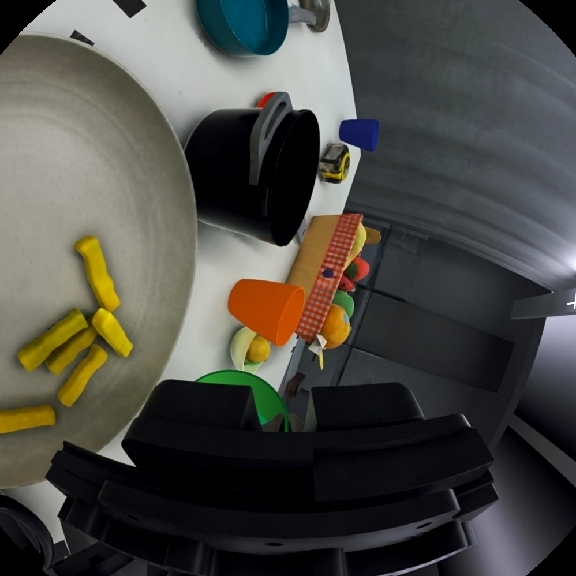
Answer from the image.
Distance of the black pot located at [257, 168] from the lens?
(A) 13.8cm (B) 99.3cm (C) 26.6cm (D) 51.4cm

A

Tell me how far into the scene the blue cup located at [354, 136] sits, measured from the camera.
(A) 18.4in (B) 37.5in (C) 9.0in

A

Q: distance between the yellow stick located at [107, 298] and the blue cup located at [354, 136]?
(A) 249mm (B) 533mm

B

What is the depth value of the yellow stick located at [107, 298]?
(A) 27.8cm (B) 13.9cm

B

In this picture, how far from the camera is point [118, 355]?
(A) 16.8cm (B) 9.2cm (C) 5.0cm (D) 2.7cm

A

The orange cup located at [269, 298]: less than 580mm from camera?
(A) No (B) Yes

B

